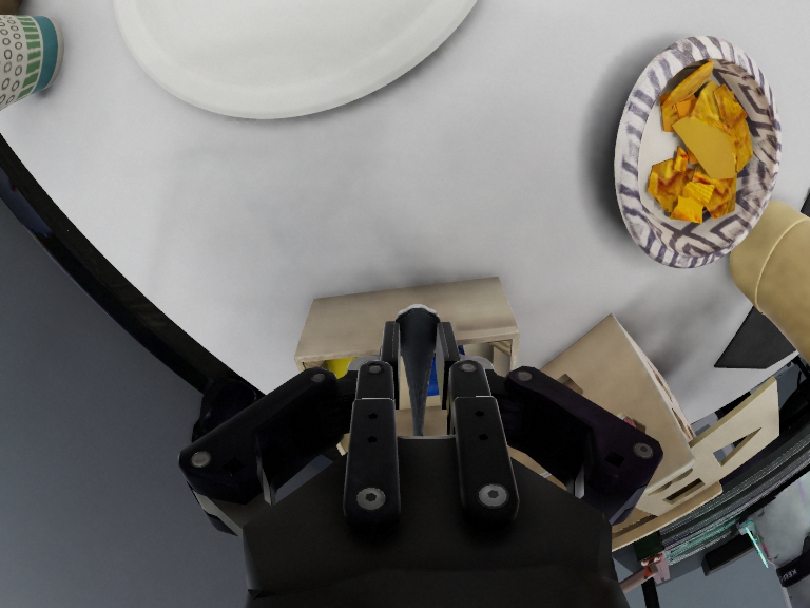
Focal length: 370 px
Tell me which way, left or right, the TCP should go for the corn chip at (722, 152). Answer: right
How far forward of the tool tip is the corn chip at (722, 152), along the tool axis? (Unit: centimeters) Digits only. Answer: 4.7
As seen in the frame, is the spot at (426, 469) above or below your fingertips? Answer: below
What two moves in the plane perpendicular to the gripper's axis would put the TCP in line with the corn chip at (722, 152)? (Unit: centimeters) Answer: right by 20.8, up by 10.8
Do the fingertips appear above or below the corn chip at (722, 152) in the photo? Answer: below
